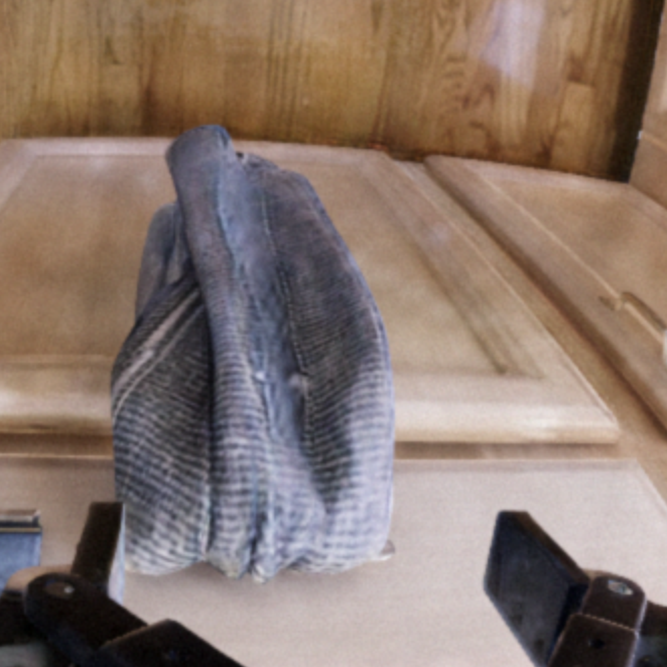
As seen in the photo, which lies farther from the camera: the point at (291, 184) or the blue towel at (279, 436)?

the point at (291, 184)

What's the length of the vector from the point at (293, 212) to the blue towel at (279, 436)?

approximately 20.3 cm

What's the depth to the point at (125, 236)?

approximately 54.6 cm

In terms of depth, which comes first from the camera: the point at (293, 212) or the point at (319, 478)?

the point at (319, 478)

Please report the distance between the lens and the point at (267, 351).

approximately 29.3 cm

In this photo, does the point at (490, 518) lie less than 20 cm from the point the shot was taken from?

no

